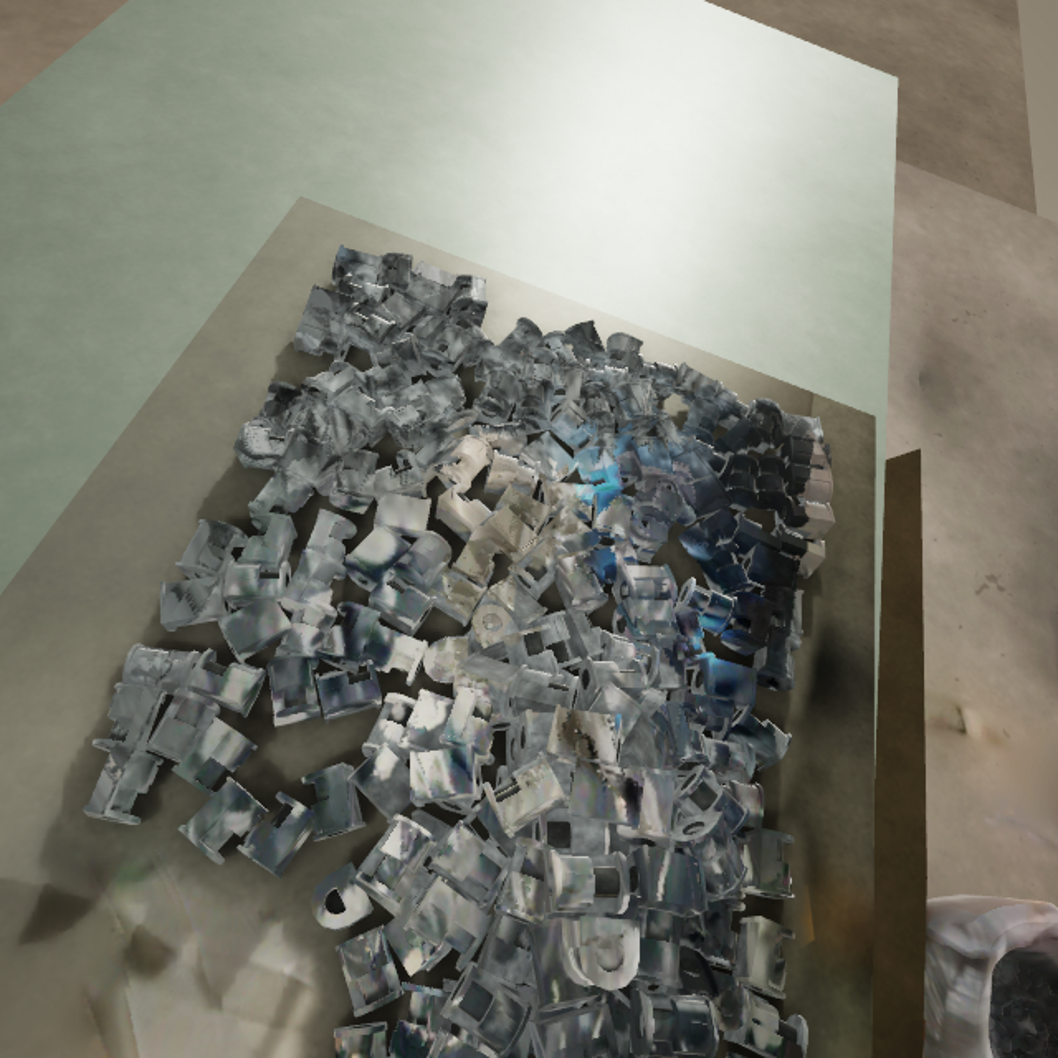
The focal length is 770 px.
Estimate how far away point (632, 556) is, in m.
0.582
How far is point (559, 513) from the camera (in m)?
0.578
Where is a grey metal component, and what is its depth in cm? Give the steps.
Position in the image: (586, 875)
Edges: (544, 881), (629, 881)
Apparent span = 629 - 544 = 85 px
True span: about 4.4 cm
Distance from the camera = focal length * true span / apparent span = 770 * 4.4 / 85 = 39.9 cm
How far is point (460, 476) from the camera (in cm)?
57.5
